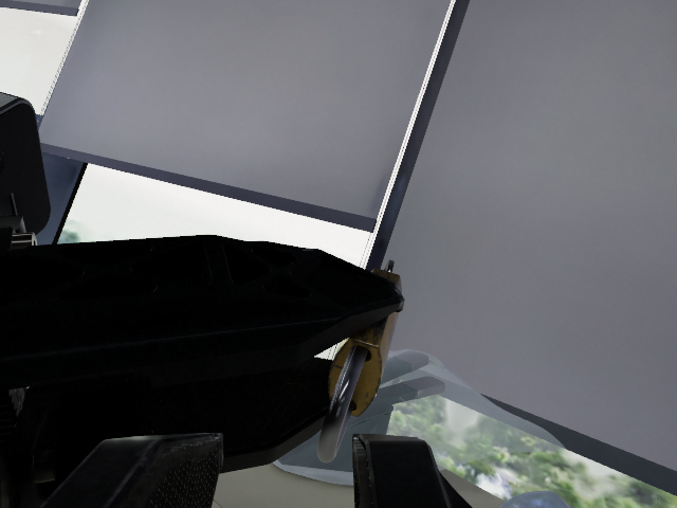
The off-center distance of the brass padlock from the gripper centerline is 1 centimetre to the right.
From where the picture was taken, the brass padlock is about 11 centimetres away.
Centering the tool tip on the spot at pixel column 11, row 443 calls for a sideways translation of 5 centimetres to the left.
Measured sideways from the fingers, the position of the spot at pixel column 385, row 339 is 2 centimetres to the right.
